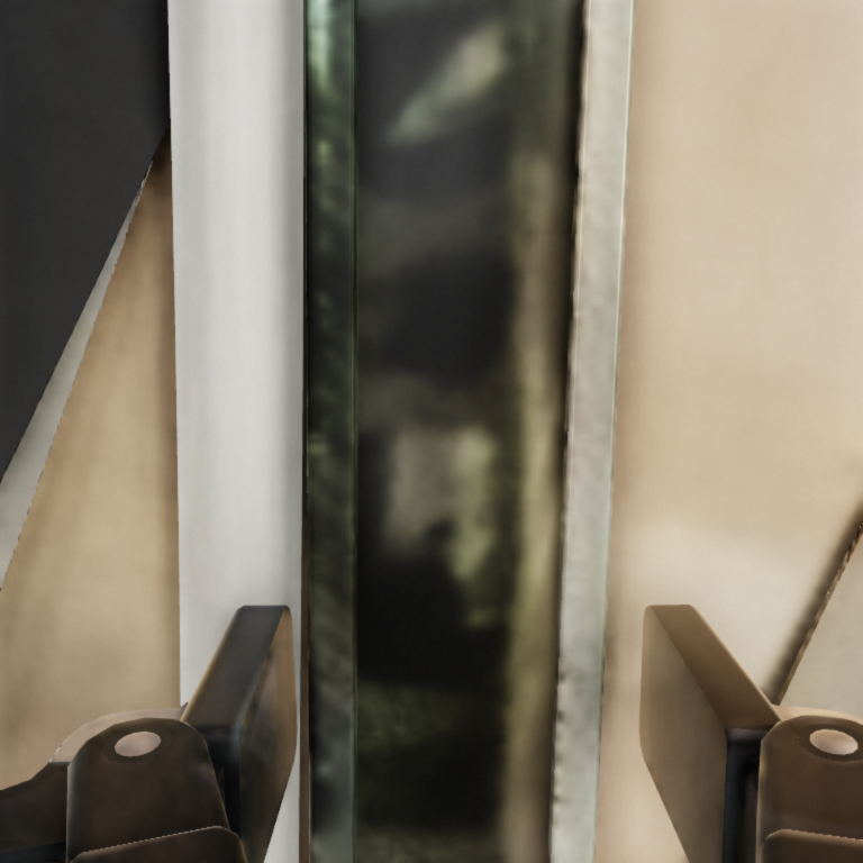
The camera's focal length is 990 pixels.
Q: What's the approach distance from the fingertips to pixel 53,700? Round it.
A: About 0.01 m, forward only.
Q: What's the approach distance from the fingertips to pixel 852,507? Round it.
A: About 0.01 m, forward only.
Q: What left-right shift would put the TCP in line with pixel 53,700? Round it.
A: Just about 0.06 m left.
Q: For the gripper to line up with pixel 53,700, what vertical move in the end effector's frame is needed? Round it.
A: Nudge it 0.01 m down.
Q: What is the fingertip distance to pixel 11,514? Round it.
A: 0.07 m, roughly.
